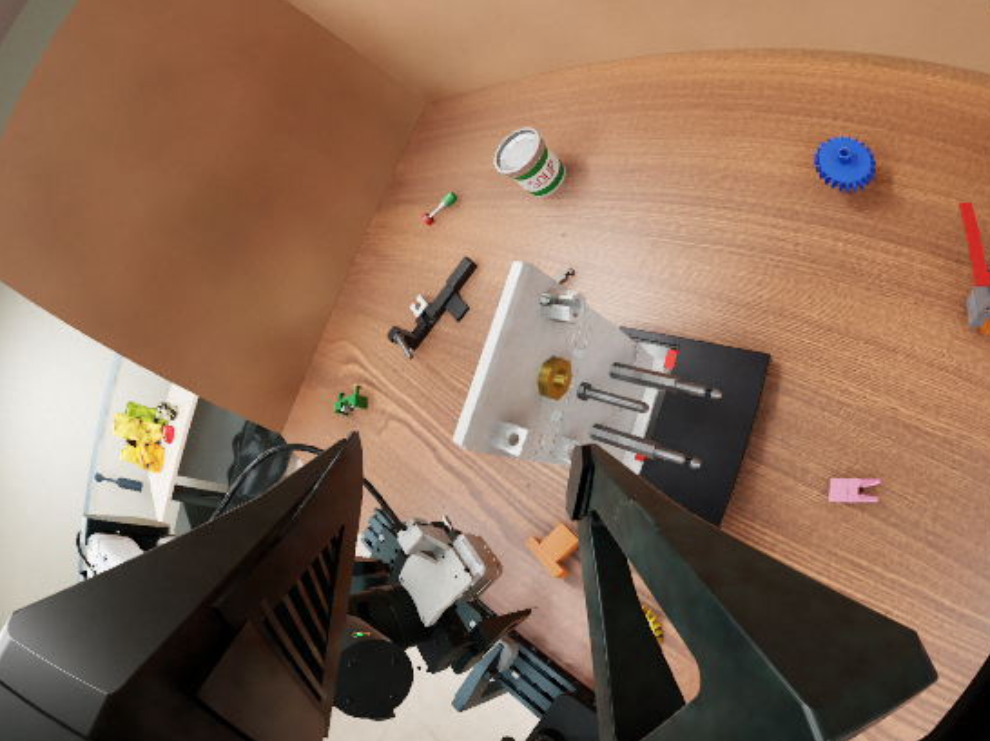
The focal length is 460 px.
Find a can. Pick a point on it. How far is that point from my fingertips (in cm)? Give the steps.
Where the fingertips would meet: at (469, 465), depth ~ 9.8 cm
Can: at (546, 171), depth ~ 56.7 cm
Forward = object depth - fingertip depth = 56.7 - 9.8 = 46.9 cm
Right of the fingertips ~ 10.8 cm
Down from the fingertips ~ -23.9 cm
Total distance = sqrt(forward**2 + right**2 + down**2) = sqrt(46.9**2 + 10.8**2 + (-23.9)**2) = 53.7 cm
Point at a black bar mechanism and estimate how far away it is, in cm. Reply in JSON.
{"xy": [439, 305], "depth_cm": 66.2}
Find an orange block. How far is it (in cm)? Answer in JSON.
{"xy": [555, 540], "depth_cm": 42.6}
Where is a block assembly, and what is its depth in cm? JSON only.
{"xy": [985, 312], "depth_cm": 18.9}
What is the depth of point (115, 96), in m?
0.53
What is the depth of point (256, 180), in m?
0.73
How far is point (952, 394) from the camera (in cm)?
22.2
